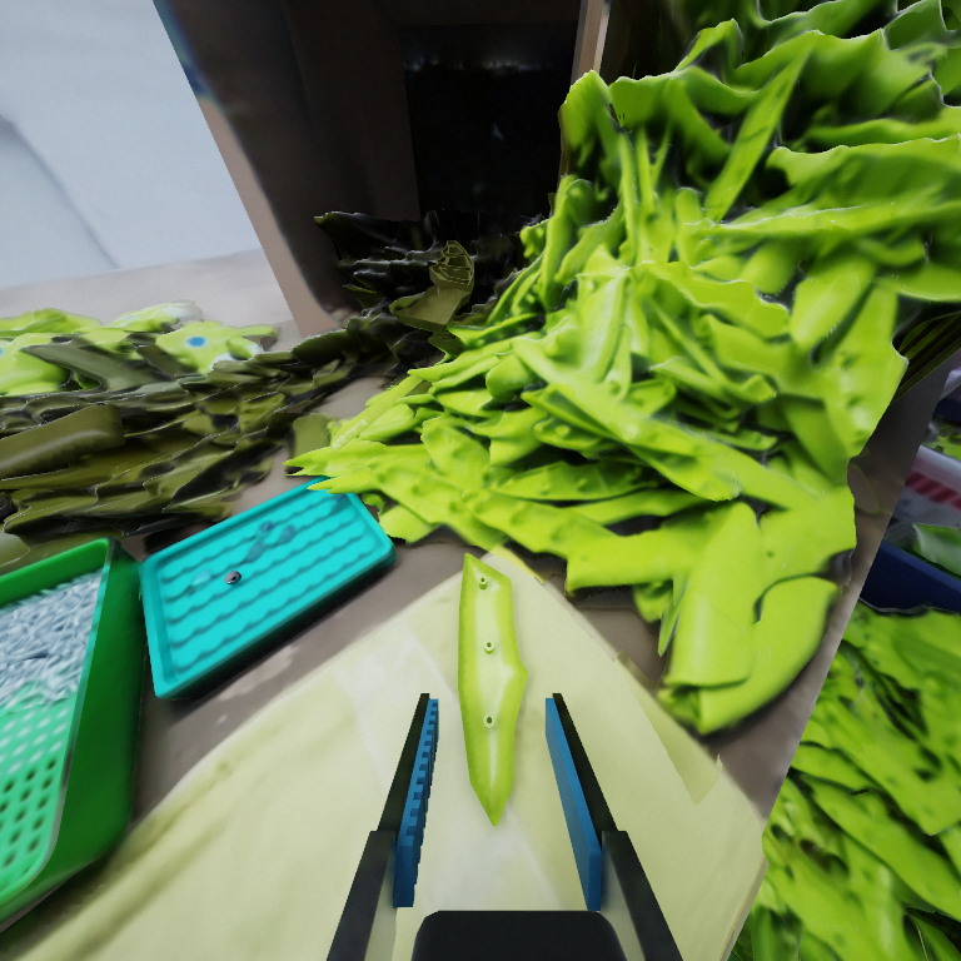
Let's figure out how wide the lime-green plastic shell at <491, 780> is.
Maybe 3.3 cm.
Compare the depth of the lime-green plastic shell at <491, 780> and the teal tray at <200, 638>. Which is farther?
The teal tray is the farther one.
